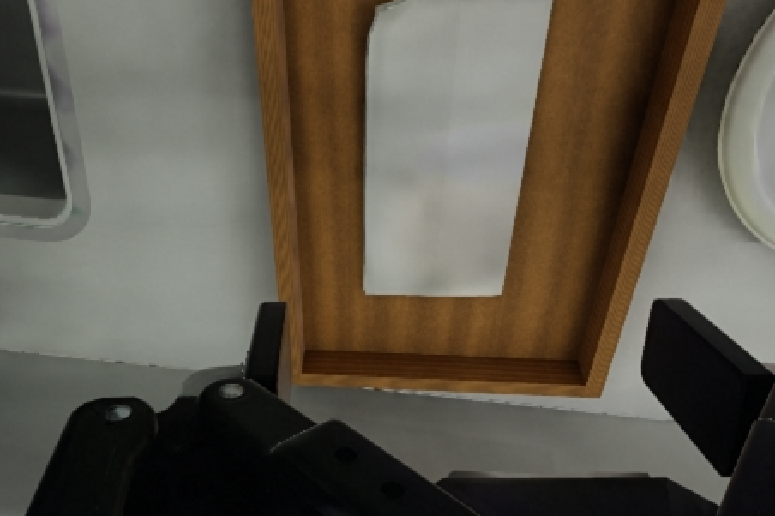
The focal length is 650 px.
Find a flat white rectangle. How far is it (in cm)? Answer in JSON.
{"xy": [456, 199], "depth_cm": 26.8}
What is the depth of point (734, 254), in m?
0.284
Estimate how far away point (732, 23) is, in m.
0.230
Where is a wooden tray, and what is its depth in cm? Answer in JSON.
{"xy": [652, 177], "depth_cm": 24.0}
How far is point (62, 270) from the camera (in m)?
0.327
